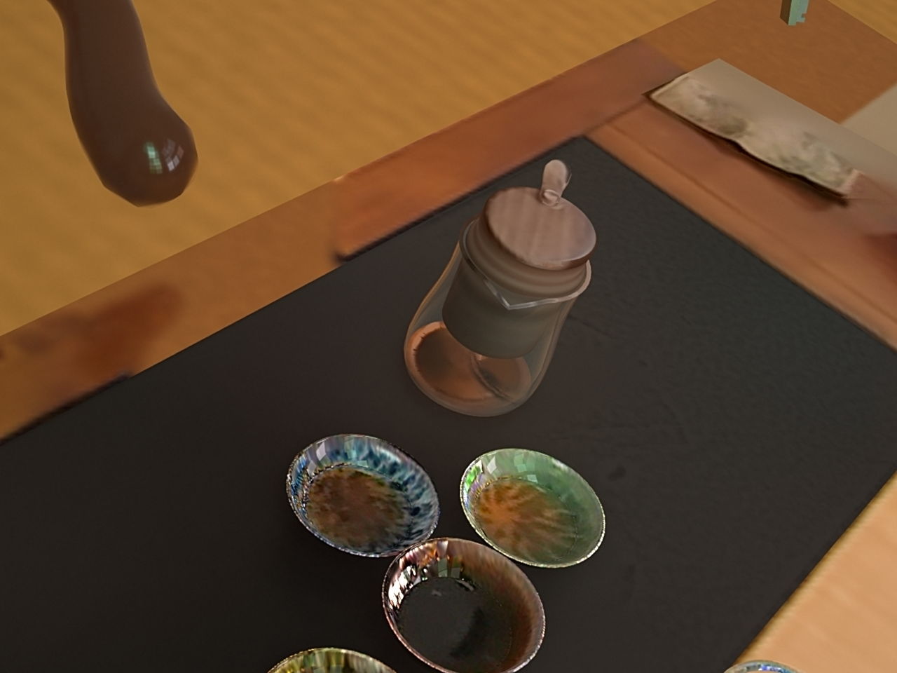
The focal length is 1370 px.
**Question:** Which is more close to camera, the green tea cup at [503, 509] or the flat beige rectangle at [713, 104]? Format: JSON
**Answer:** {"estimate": "green tea cup"}

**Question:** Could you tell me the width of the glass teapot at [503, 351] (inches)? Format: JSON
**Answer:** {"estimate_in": 3.0}

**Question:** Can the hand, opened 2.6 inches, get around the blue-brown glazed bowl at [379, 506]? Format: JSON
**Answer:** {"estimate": false}

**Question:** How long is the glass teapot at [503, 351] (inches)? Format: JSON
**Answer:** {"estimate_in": 6.2}

